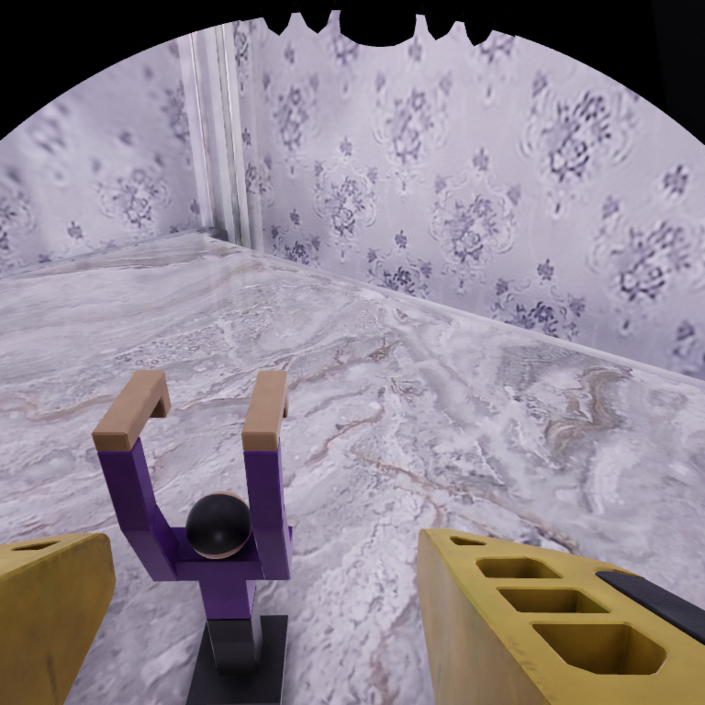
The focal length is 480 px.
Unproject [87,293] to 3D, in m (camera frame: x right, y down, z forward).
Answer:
(-0.169, -0.038, 0.307)

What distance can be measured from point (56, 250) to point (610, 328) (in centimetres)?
41.0

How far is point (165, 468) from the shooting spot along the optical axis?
169mm

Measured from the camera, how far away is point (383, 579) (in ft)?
0.44

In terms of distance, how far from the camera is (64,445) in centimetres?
17.9

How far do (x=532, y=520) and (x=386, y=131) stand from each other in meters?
0.30

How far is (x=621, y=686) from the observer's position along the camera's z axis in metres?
0.04

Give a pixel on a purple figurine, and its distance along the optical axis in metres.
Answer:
(229, 571), 0.090 metres

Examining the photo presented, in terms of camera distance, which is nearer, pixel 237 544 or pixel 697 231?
pixel 237 544

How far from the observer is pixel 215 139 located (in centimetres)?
41.9

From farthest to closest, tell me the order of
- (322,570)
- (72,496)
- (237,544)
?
(72,496) → (322,570) → (237,544)

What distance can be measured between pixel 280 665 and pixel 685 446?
0.17m

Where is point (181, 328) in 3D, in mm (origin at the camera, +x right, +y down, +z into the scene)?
(-95, -13, 266)

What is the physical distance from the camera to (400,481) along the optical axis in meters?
0.17

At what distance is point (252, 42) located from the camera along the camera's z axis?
0.40 meters

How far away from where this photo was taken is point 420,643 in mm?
118

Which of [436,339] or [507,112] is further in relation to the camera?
[507,112]

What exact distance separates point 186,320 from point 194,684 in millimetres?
201
